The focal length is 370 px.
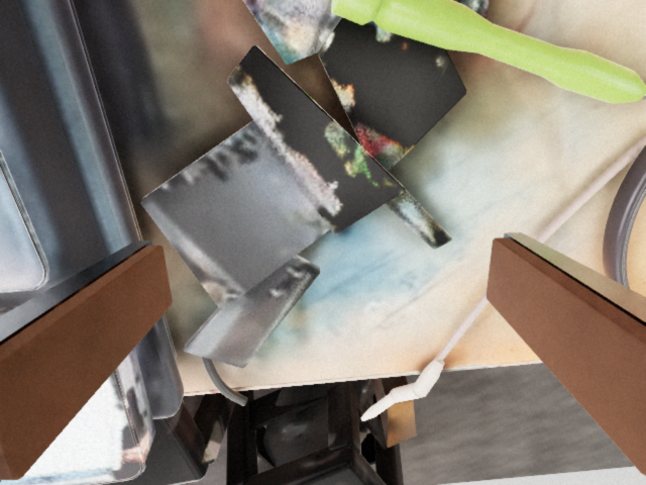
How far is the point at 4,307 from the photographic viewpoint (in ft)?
0.406

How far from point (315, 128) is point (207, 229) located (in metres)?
0.050

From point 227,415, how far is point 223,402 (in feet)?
0.110

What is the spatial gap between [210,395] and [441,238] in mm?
832

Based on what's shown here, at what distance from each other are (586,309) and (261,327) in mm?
111

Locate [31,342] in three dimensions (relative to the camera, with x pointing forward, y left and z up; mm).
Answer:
(47, 37, -13)

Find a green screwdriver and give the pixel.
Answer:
(558, 63)

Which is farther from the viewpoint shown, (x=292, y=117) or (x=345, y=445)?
(x=345, y=445)

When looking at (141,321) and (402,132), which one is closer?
(141,321)

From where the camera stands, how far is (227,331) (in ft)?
0.456

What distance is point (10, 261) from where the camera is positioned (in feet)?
0.371

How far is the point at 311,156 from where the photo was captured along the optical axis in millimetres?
123

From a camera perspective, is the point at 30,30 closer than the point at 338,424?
Yes

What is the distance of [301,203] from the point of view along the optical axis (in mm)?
131

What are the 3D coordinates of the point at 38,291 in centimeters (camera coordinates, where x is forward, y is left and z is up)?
(12.2, 9.5, -1.6)

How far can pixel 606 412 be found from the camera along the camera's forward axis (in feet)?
0.159

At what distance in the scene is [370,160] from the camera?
125mm

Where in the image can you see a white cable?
(413,393)

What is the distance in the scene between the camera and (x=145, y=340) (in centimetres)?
13.5
